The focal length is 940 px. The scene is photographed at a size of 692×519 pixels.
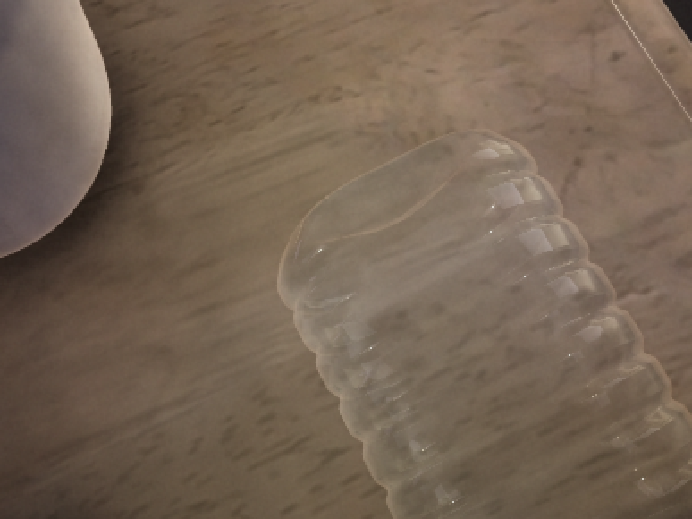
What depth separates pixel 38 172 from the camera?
20.0 centimetres

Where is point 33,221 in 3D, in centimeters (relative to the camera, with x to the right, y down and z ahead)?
(-7.2, -0.9, 21.7)

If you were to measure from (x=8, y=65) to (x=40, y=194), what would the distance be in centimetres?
4.9

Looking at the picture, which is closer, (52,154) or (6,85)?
(6,85)

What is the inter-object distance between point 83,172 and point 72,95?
2.9cm

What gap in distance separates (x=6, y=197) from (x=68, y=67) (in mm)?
30

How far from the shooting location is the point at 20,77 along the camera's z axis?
0.169m

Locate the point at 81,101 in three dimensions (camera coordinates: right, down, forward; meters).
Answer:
(-0.058, -0.034, 0.205)

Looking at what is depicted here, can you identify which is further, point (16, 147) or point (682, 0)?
point (682, 0)

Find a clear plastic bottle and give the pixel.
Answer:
(399, 256)

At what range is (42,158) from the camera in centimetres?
19.7

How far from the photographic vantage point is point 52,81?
7.22 inches

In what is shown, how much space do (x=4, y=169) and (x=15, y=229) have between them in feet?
0.108

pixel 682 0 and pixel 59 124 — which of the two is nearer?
pixel 59 124

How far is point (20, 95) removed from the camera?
17.2 cm

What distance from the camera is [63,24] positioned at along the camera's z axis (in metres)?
0.183

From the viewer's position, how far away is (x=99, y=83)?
0.219 metres

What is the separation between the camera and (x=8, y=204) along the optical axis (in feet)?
0.655
